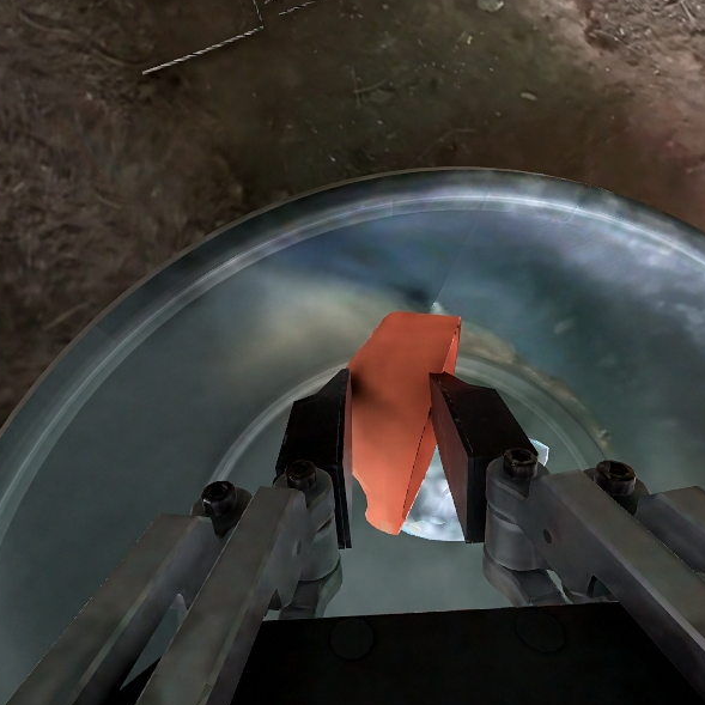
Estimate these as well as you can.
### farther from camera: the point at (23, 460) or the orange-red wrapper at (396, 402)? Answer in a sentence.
As for the point at (23, 460) and the orange-red wrapper at (396, 402), the farther away is the point at (23, 460).

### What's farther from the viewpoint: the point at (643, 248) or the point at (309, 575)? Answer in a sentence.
Looking at the point at (643, 248) and the point at (309, 575), the one further back is the point at (643, 248).

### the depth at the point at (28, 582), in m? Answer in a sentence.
The point at (28, 582) has a depth from the camera of 0.162 meters.

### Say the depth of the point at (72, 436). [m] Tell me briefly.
The point at (72, 436) is at a depth of 0.158 meters.

